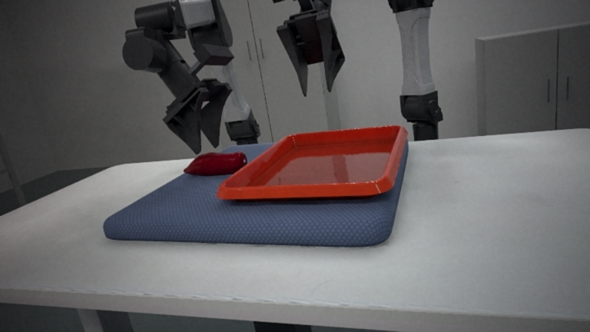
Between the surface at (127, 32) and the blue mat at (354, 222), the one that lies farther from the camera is the surface at (127, 32).
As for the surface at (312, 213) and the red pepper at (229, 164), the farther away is the red pepper at (229, 164).
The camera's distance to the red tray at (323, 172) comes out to six hundred seventy-one millimetres.
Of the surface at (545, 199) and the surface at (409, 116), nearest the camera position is the surface at (545, 199).
